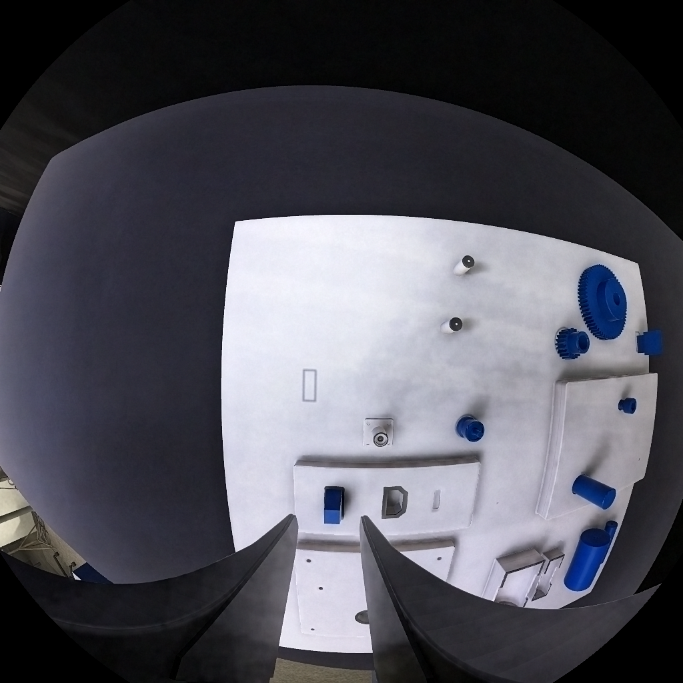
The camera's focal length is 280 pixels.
Q1. Out of the spot at pixel (x=305, y=88) and the large blue cylinder near (x=583, y=540), which one is the farther away?
A1. the spot at pixel (x=305, y=88)

Q2. how far apart the large blue cylinder near (x=583, y=540) and the blue peg near (x=605, y=495)
Use mm.
A2. approximately 89mm

Q3. How far is the blue peg near (x=605, y=495) from me, looking through this camera, in mm?
A3. approximately 101mm

Q4. What is the distance between the camera and the spot at pixel (x=369, y=389), in mm?
A4. approximately 163mm

Q5. Tell me the distance from the camera to the small blue gear near (x=568, y=345). Use mm.
A5. approximately 147mm

Q6. what is distance of the spot at pixel (x=439, y=343) to the camera
Use mm.
A6. approximately 163mm

